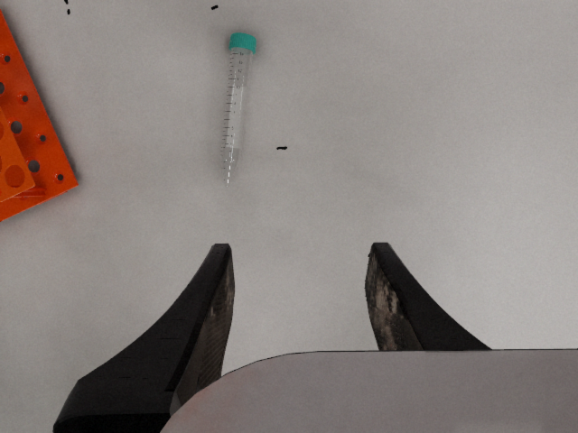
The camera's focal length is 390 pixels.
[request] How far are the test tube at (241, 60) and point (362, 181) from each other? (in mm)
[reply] 134 millimetres
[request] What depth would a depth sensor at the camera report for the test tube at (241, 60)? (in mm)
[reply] 301 millimetres
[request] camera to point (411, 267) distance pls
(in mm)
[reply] 319 millimetres
